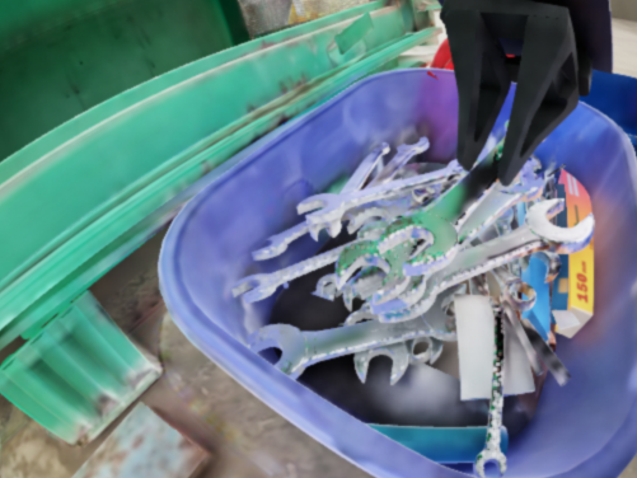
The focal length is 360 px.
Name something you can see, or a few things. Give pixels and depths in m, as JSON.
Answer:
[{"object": "rusty long beam", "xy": [162, 463], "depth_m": 0.141}, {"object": "big wrench", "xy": [486, 257], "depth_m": 0.171}]

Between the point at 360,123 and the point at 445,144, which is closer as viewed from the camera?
the point at 360,123

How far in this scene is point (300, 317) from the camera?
214mm

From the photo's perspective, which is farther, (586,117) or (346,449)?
(586,117)

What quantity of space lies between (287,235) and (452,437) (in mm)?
148

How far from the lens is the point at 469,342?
147 millimetres

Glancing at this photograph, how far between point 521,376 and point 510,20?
0.161 metres

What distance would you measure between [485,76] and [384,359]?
16.7 cm

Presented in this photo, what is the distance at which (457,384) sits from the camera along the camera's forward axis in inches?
6.63

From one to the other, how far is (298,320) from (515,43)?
219mm

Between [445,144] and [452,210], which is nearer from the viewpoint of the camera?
[452,210]

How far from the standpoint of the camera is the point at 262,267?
22.4 cm

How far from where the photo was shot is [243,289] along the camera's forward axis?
0.196 meters

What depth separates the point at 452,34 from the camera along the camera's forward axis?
0.150m

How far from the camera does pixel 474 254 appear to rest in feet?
0.575

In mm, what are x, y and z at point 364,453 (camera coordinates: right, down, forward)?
(13, 57, 84)

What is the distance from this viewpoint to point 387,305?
15.0 centimetres

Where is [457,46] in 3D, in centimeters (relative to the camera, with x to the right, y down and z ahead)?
(7.0, -9.3, 15.0)
